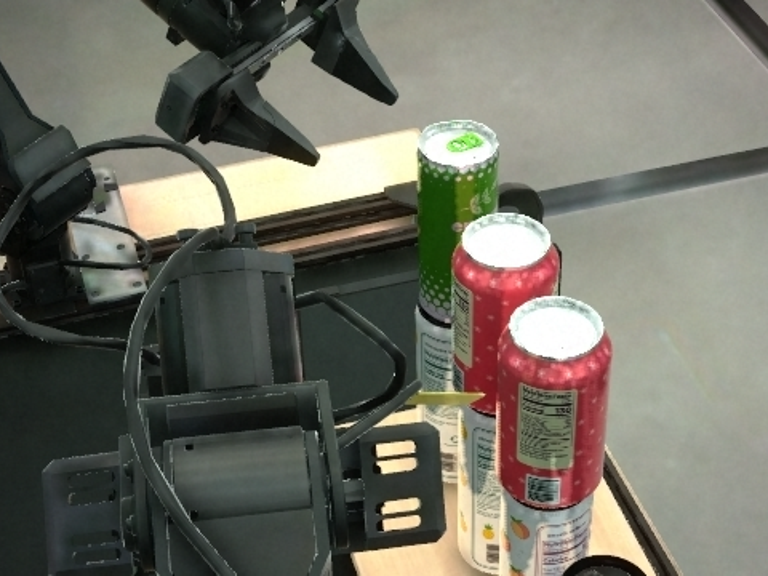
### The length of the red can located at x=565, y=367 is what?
Roughly 12.8 centimetres.

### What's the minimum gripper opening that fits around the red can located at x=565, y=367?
Roughly 6.5 centimetres.

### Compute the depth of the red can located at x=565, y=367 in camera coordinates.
Roughly 95.7 centimetres.

